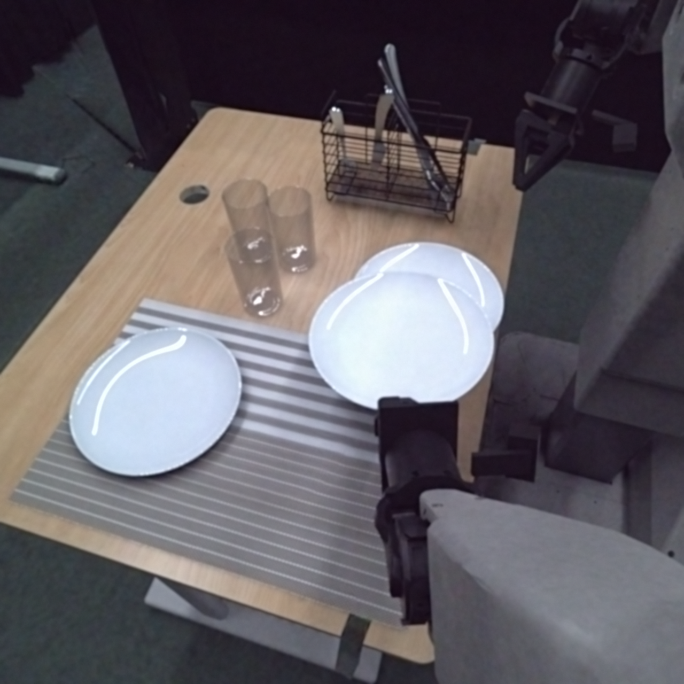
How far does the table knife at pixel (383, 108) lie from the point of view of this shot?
Roughly 66.6 cm.

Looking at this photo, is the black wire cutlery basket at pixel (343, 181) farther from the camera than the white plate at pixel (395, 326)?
yes

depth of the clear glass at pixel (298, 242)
Approximately 73.2 cm.

